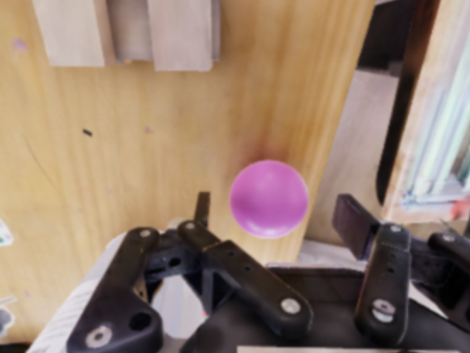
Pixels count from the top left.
### From this photo, how wide is the pink toy ball near (254, 202)? Measure in m. Just the number.
0.047

### Camera distance of the pink toy ball near (254, 202)? Measure in m. Just the number.
0.149

